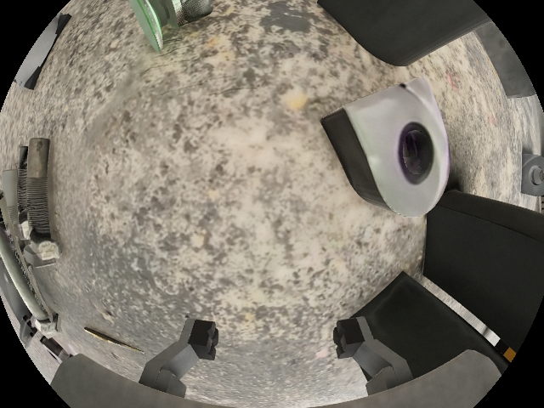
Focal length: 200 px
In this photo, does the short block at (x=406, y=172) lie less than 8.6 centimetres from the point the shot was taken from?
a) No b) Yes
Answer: a) No
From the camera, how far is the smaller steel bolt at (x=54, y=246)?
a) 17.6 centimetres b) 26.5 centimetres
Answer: a) 17.6 centimetres
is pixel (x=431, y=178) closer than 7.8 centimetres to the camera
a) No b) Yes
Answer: a) No
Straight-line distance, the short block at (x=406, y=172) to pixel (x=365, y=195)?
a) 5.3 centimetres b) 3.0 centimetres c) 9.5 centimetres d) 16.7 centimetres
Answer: a) 5.3 centimetres
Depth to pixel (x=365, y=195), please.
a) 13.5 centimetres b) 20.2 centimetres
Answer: b) 20.2 centimetres
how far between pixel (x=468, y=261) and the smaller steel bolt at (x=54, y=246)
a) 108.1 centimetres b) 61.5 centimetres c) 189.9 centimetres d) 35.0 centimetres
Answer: b) 61.5 centimetres
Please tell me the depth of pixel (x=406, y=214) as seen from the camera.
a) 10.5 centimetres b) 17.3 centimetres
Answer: b) 17.3 centimetres
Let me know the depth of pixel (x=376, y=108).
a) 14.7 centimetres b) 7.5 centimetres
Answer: a) 14.7 centimetres
